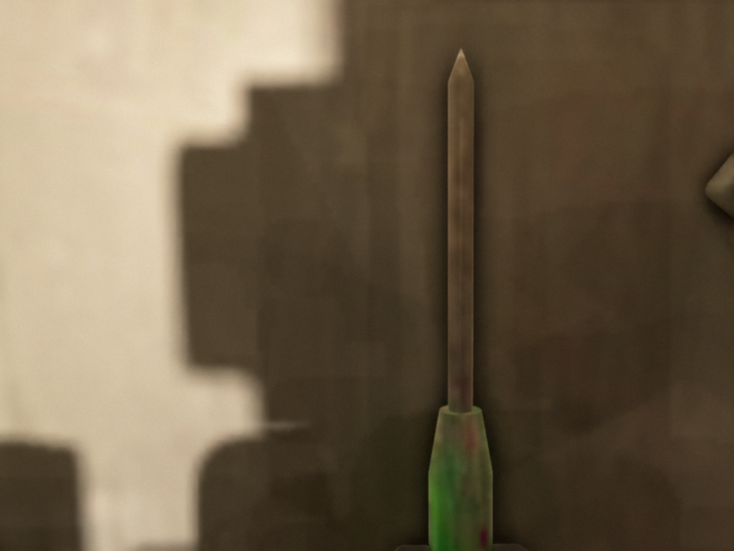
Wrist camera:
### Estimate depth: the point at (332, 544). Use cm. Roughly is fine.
11cm

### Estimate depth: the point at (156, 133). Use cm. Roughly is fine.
11cm

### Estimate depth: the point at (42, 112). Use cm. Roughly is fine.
11cm

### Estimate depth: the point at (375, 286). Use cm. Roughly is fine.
11cm

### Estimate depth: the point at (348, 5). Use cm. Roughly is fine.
10cm

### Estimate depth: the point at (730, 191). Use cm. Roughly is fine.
10cm

